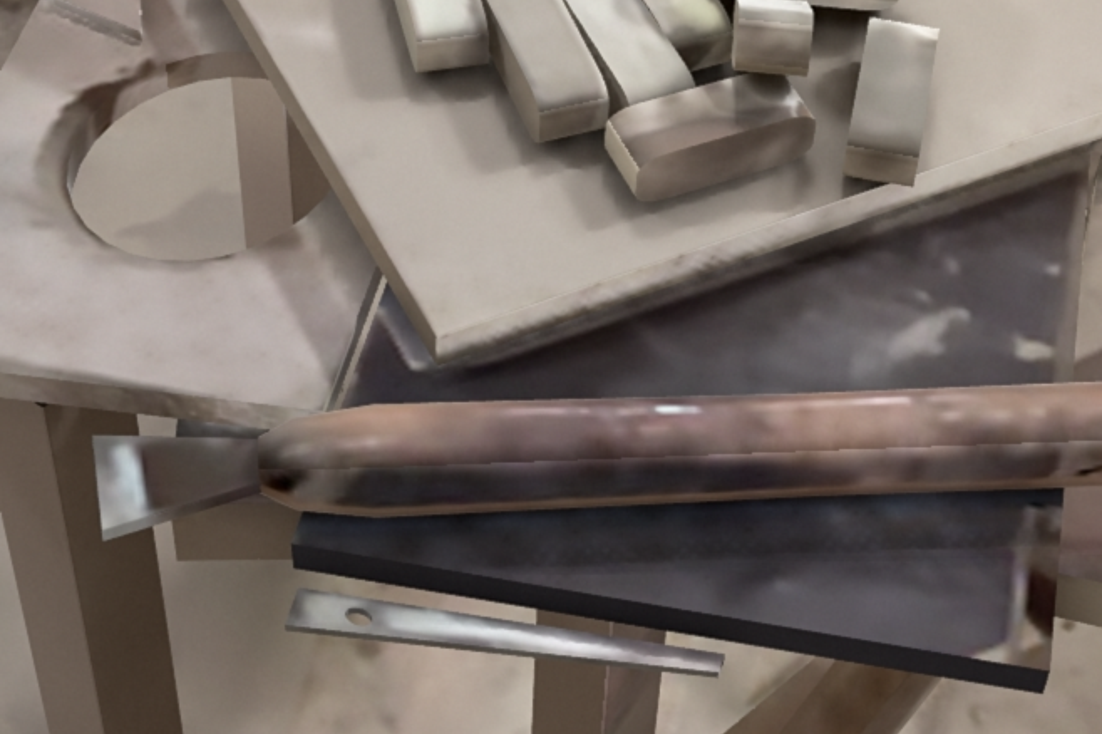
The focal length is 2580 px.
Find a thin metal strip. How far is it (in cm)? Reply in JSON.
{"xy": [576, 647], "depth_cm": 72.8}
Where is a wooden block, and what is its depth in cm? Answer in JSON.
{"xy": [761, 49], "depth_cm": 79.9}
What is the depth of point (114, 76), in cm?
85.3
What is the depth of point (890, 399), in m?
0.745
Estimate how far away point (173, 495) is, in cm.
71.0
